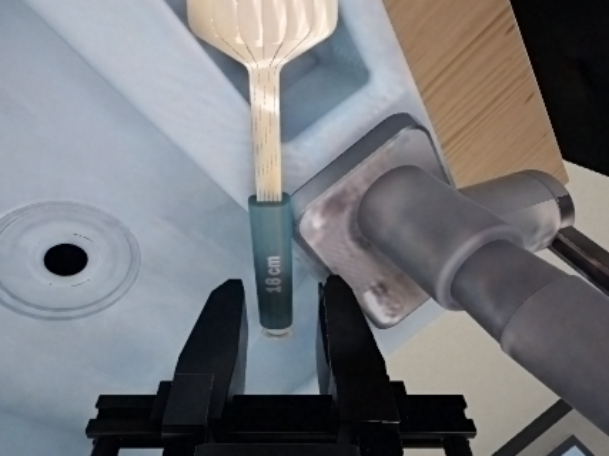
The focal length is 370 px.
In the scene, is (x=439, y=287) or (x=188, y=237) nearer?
(x=439, y=287)

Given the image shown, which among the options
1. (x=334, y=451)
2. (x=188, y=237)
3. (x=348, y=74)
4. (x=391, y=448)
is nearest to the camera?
(x=334, y=451)

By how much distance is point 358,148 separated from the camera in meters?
0.120

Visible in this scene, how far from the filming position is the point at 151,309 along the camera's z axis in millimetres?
198

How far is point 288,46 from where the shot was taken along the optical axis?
98mm

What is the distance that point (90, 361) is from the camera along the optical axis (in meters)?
0.199

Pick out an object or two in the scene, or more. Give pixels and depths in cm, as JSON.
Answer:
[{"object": "spatula", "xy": [258, 17], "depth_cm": 9.4}]

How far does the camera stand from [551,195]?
0.111m

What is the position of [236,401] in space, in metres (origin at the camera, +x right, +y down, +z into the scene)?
(-0.019, 0.047, 0.101)

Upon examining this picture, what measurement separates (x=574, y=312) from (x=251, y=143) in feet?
0.280

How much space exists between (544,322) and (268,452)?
5.8cm

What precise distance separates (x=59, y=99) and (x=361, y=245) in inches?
4.91

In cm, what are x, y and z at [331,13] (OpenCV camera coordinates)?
(0.7, -5.6, 9.6)

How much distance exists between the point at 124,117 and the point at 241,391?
113 mm

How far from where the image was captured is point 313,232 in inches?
4.89

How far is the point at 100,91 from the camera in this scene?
13.7 cm

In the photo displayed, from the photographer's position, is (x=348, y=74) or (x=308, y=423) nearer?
(x=308, y=423)

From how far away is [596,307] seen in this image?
0.074m
